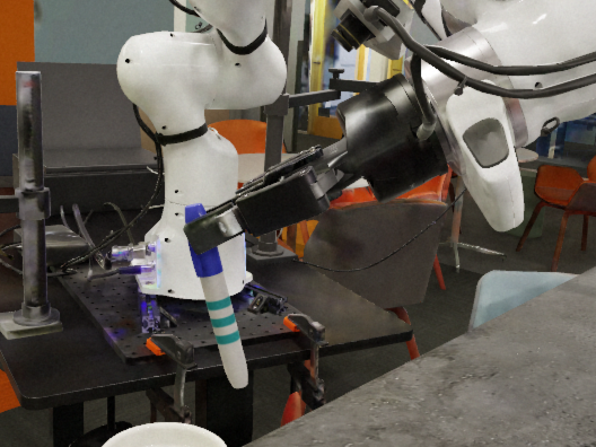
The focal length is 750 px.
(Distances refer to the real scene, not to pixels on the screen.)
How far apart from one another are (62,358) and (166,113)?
0.365m

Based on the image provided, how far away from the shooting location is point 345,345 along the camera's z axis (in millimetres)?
1115

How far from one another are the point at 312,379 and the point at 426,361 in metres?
0.165

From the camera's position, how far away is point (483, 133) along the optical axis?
451mm

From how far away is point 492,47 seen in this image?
46.6cm

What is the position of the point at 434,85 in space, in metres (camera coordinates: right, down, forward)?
(0.084, -0.086, 0.467)

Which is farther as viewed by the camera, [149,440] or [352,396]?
[352,396]

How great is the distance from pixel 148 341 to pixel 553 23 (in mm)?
724

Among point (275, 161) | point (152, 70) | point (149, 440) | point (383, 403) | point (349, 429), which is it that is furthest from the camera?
point (275, 161)

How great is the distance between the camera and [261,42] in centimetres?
104.6

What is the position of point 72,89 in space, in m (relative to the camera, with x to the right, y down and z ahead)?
(-0.588, -0.350, 1.948)

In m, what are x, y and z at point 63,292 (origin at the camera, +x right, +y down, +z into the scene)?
(-0.390, 0.116, 1.242)

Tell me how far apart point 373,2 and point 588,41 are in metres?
0.140

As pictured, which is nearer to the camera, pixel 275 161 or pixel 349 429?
pixel 349 429

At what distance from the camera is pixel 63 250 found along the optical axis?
51.99 inches

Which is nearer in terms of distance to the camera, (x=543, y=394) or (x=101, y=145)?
(x=543, y=394)

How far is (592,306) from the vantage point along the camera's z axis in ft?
4.337

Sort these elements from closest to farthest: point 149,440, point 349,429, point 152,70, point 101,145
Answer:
point 149,440
point 349,429
point 152,70
point 101,145

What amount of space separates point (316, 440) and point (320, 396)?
0.244 meters

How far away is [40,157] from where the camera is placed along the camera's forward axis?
103.7 centimetres

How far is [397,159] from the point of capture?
479 millimetres

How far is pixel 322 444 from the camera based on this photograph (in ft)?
2.699

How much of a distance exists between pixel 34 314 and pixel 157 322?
0.178 m
